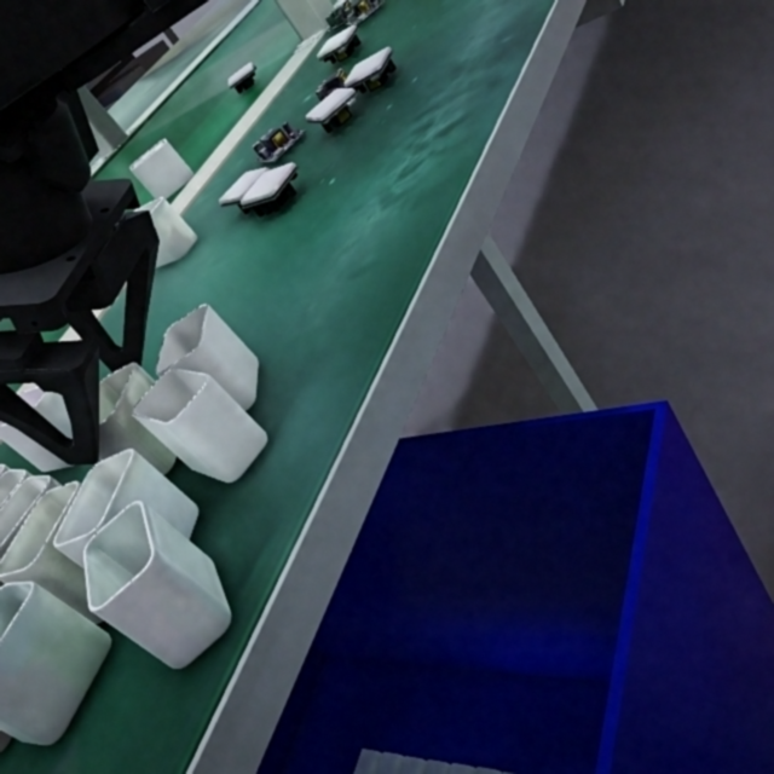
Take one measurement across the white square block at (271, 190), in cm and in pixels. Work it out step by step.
Physical size ≈ 4.6 cm
Endpoints: (252, 209), (298, 166)
Size in pixels = √((298 - 252)² + (209 - 166)²) = 63 px
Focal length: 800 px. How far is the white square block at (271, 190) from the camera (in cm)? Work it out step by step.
Distance = focal length · physical size / size in pixels = 800 · 4.6 / 63 = 58.4 cm
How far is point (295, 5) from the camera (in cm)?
92.0
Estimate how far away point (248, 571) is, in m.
0.305
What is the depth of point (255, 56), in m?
1.097
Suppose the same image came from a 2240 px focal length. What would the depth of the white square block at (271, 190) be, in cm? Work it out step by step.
Distance = focal length · physical size / size in pixels = 2240 · 4.6 / 63 = 163.6 cm
